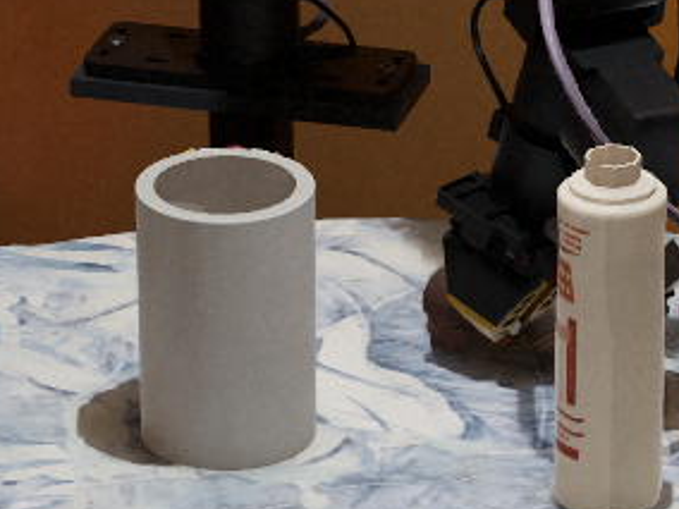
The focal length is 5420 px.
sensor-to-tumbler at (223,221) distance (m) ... 2.85
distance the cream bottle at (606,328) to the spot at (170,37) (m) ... 0.66
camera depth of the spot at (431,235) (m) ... 3.19
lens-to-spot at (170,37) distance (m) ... 3.40
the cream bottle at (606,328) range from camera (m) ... 2.81
